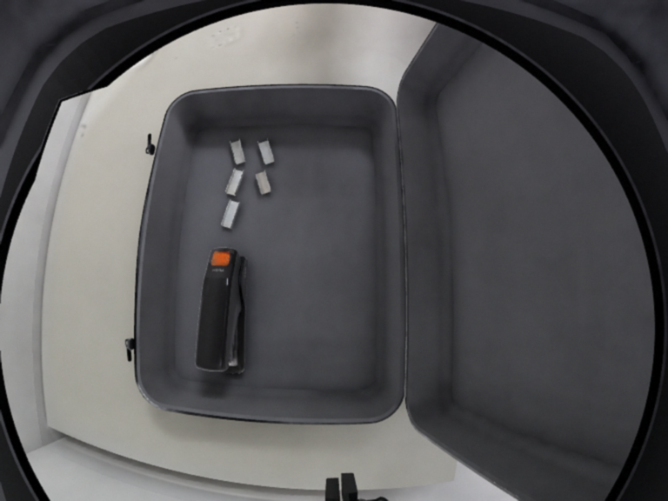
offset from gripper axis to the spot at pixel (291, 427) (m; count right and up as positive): -0.047, -0.057
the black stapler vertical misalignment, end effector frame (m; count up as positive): +0.089
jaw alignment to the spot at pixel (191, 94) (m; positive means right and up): -0.168, +0.331
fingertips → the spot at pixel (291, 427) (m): 0.188
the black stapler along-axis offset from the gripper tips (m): 0.117
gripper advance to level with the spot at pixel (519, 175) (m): 0.029
